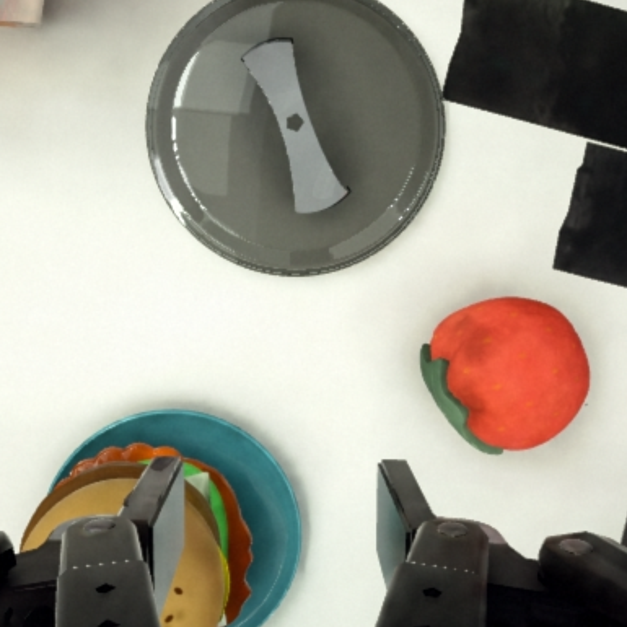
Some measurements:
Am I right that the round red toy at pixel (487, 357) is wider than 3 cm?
Yes
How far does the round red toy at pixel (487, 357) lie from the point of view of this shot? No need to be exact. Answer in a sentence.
The distance between the camera and the round red toy at pixel (487, 357) comes out to 24 cm.
